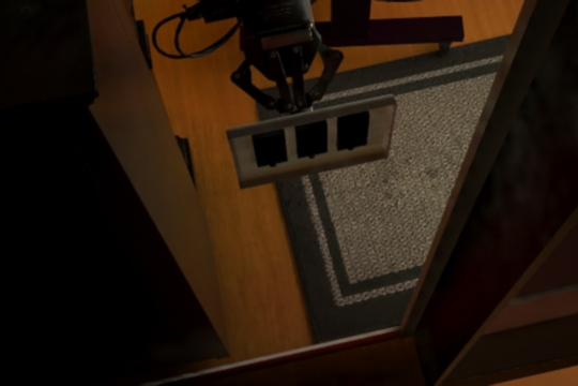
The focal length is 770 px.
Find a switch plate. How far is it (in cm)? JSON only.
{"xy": [292, 154], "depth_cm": 86.0}
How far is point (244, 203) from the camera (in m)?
2.074
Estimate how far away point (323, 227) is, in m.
2.026
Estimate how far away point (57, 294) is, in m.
1.226
